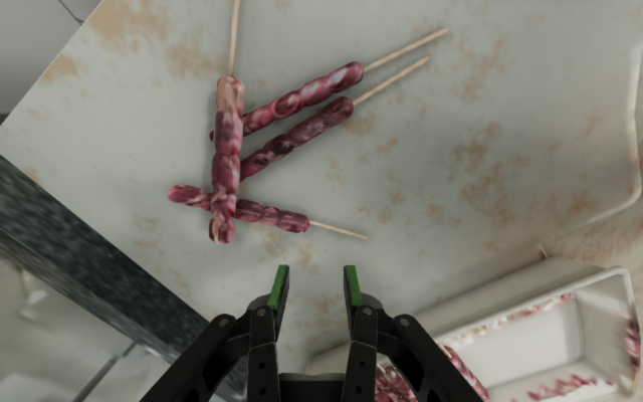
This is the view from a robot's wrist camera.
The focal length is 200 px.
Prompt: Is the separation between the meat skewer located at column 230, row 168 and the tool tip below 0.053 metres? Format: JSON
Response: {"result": false}

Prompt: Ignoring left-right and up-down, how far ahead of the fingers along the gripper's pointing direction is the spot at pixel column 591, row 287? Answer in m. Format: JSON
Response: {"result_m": 0.057}

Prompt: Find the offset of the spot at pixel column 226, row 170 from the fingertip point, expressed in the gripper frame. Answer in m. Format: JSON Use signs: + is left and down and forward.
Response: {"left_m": 0.077, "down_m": -0.077, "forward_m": 0.038}

